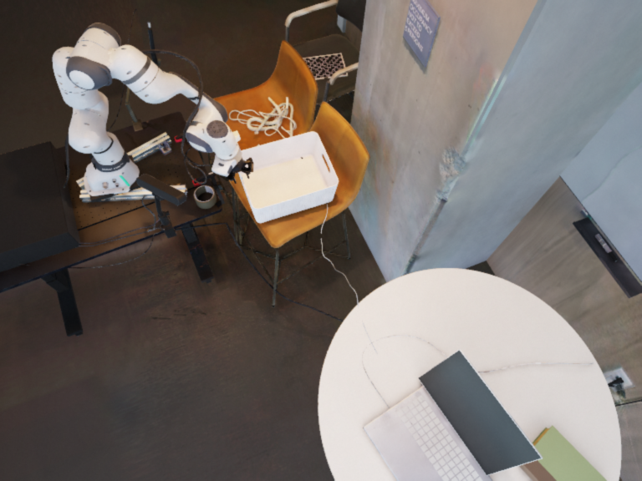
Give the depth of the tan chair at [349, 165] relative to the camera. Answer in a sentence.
The tan chair at [349, 165] appears at a camera distance of 6.3 ft.

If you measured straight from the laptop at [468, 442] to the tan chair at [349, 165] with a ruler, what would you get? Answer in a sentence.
The distance of the laptop at [468, 442] from the tan chair at [349, 165] is about 3.8 ft.

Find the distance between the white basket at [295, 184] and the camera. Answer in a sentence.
The scene depth at the white basket at [295, 184] is 6.7 ft.

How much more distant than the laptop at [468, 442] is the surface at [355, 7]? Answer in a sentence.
The offset in depth of the surface at [355, 7] relative to the laptop at [468, 442] is 4.6 ft.

